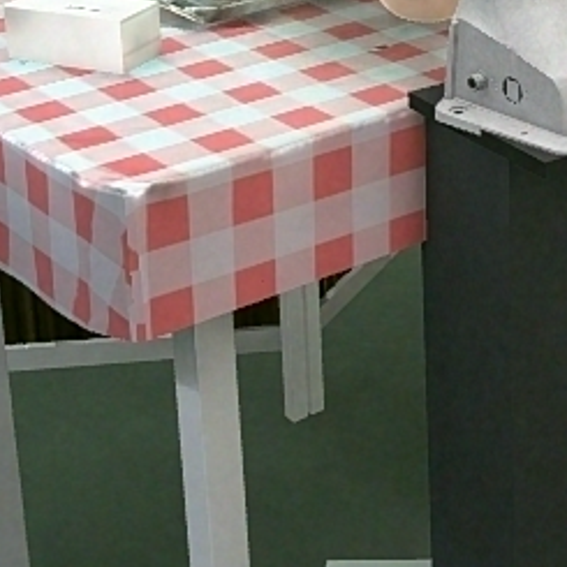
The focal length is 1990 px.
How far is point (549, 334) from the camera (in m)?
1.75
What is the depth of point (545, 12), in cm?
165.6
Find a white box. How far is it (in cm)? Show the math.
Position in the image: (79, 21)
Edge pixels: (5, 20), (161, 40)
Apparent size = √((161 - 5)² + (40 - 20)²) = 157 px
True size ≈ 14.5 cm
Distance = focal length × true size / apparent size = 1990 × 14.5 / 157 = 183.8 cm
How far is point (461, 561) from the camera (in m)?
1.89
